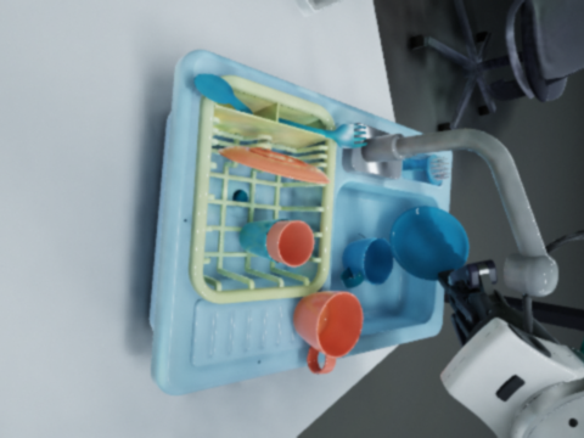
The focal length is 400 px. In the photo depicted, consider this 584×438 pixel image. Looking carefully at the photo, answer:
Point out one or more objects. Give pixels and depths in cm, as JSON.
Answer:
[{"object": "chair", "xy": [557, 52], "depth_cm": 143.5}, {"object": "orange plate", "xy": [293, 169], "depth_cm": 31.8}, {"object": "blue cup", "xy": [376, 256], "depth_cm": 51.2}, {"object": "yellow-green dish rack", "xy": [265, 101], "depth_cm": 35.7}, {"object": "blue plate", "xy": [428, 228], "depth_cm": 50.4}, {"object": "blue scrub brush", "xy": [432, 167], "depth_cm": 50.6}]

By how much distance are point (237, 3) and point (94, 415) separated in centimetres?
43.0

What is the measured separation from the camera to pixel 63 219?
35.4cm

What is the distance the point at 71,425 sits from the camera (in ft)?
1.19

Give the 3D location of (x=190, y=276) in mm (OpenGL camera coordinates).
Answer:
(-76, -44, -312)

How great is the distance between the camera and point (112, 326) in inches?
14.93

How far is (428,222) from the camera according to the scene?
0.51m

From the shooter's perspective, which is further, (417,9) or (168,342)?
(417,9)

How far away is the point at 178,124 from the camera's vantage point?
31.2 cm

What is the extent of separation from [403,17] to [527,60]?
0.53 m

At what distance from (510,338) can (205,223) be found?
232mm

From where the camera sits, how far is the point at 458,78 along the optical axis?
1933 millimetres

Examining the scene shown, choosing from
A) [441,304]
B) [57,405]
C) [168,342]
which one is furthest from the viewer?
[441,304]

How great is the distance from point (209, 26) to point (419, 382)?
1.80m

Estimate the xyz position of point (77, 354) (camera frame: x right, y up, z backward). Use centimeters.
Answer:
(-18.2, -11.6, -36.3)

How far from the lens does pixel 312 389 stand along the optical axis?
1.730 feet

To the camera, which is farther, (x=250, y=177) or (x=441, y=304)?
(x=441, y=304)

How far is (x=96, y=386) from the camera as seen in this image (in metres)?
0.37
